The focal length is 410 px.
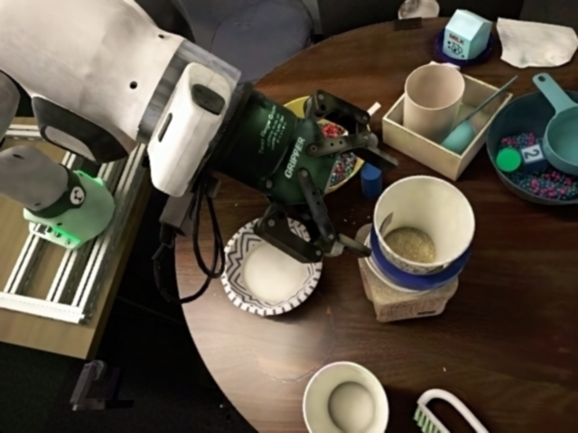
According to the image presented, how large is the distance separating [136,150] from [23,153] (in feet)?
0.967

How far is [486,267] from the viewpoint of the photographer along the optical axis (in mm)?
556

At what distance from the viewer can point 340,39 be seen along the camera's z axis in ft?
2.572

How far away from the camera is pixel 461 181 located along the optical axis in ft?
2.016

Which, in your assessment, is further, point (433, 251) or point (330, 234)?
point (433, 251)

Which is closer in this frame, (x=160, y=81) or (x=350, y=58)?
(x=160, y=81)

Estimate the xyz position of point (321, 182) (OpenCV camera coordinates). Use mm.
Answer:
(27, -29, 352)

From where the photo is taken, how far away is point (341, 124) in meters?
0.394

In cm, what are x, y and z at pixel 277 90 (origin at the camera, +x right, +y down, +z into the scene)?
(-2.1, -23.4, 76.4)

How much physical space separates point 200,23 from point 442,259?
1.764 m

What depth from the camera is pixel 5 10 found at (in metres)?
0.253

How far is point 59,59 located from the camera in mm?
265

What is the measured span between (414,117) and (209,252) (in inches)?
14.57

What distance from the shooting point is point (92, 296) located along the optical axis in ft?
3.015

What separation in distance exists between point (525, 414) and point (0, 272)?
3.754 feet

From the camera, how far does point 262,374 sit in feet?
1.835

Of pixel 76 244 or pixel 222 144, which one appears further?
pixel 76 244

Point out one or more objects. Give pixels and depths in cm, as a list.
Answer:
- number block (538, 162): 56.3 cm
- teal measuring cup (560, 135): 58.2 cm
- white napkin (549, 44): 67.2 cm
